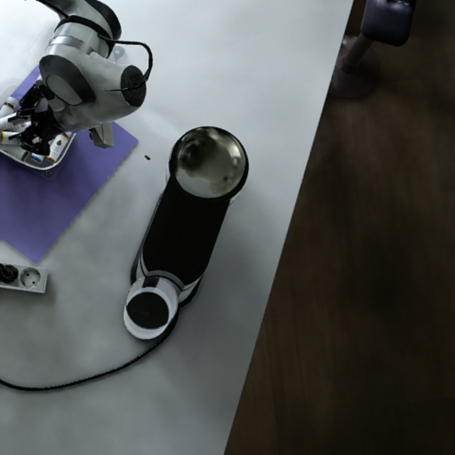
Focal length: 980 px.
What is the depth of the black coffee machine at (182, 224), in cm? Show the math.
True size ~ 28.1 cm
Endpoints: (160, 277), (224, 129)
Apparent size = sqrt((224 - 160)**2 + (277 - 129)**2) = 161 px
Distance = focal length * true size / apparent size = 980 * 28.1 / 161 = 171.0 cm
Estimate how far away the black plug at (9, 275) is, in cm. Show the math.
True size ~ 3.8 cm
Endpoints: (9, 265), (9, 285)
Apparent size = 285 - 265 = 20 px
Distance = focal length * true size / apparent size = 980 * 3.8 / 20 = 186.2 cm
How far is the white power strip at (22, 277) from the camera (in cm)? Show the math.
True size ~ 4.7 cm
Endpoints: (21, 290), (24, 265)
Apparent size = sqrt((24 - 21)**2 + (290 - 265)**2) = 25 px
Distance = focal length * true size / apparent size = 980 * 4.7 / 25 = 184.2 cm
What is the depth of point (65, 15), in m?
1.654
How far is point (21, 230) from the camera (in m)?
1.949
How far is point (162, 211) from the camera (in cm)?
169.2
